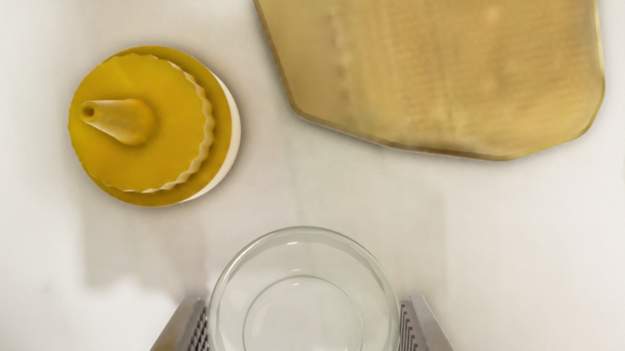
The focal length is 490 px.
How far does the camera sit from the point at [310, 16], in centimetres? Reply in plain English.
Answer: The point at [310, 16] appears at a camera distance of 17.3 cm.
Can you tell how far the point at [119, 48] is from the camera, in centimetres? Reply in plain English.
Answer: From the lens, the point at [119, 48] is about 18.0 cm away.
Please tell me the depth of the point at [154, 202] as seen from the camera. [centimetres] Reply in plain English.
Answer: The point at [154, 202] is at a depth of 16.1 cm.
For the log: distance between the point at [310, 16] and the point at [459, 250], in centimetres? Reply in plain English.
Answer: The point at [310, 16] and the point at [459, 250] sit about 10.1 cm from each other.
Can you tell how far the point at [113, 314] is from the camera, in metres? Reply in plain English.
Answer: The range from the camera to the point at [113, 314] is 0.182 m.
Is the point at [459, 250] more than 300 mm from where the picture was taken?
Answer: No
